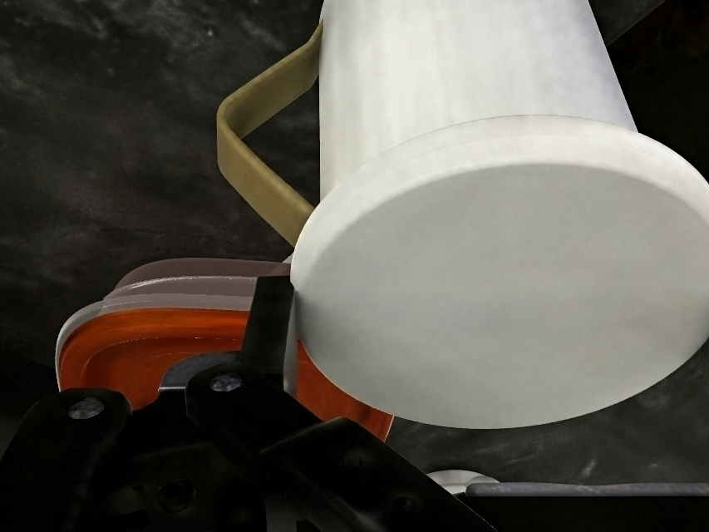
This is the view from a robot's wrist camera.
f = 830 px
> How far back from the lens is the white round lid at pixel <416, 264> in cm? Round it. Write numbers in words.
Fourteen centimetres
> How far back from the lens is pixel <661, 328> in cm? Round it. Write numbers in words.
Sixteen centimetres
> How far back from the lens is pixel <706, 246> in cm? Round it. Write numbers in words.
Fourteen centimetres
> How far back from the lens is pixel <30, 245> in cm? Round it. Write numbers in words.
Thirty-eight centimetres
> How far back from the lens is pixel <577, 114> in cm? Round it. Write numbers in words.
Twenty centimetres
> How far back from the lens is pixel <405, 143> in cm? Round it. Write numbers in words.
Fourteen centimetres
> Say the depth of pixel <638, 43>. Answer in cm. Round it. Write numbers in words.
Fifty-one centimetres
